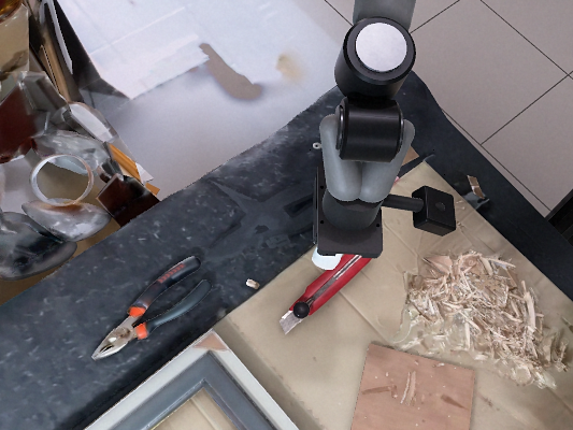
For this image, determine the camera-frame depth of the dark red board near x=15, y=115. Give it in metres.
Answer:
1.020 m
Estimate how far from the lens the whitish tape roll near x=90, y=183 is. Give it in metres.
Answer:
0.995 m
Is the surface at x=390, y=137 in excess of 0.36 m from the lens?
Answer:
yes
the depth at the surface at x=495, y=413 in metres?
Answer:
0.869 m
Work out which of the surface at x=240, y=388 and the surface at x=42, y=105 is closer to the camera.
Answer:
the surface at x=240, y=388
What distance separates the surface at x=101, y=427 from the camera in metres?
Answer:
0.796 m
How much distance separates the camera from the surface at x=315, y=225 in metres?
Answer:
0.736 m
